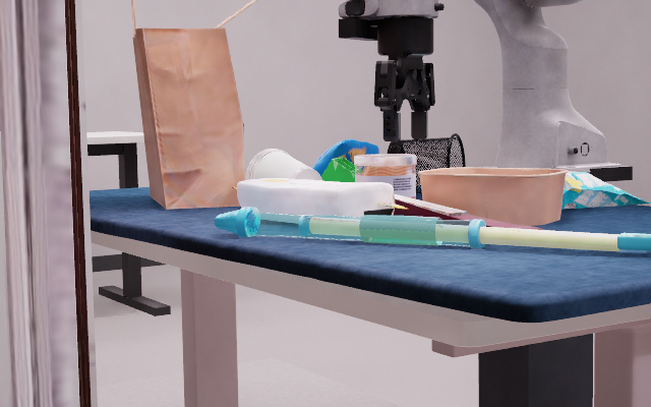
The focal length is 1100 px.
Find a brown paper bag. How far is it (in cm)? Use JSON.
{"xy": [187, 165], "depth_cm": 147.7}
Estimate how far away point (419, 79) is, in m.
1.478
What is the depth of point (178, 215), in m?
1.411
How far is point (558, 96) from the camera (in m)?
1.838
